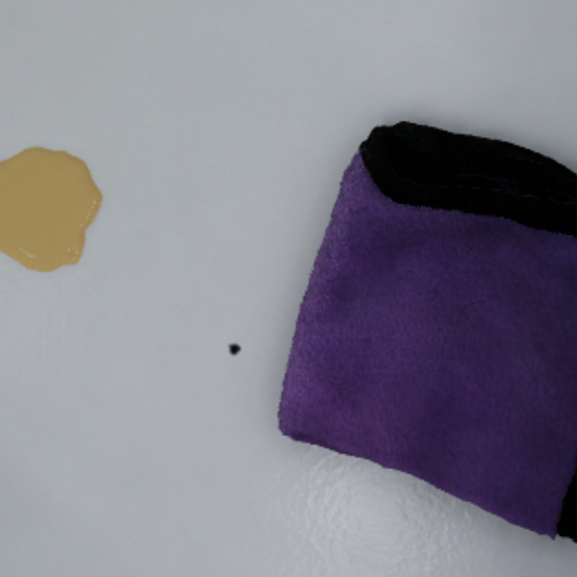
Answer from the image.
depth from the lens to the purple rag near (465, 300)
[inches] 10.2 in
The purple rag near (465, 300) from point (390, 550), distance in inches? 3.6 in
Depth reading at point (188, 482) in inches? 11.3 in
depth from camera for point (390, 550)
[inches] 10.8 in
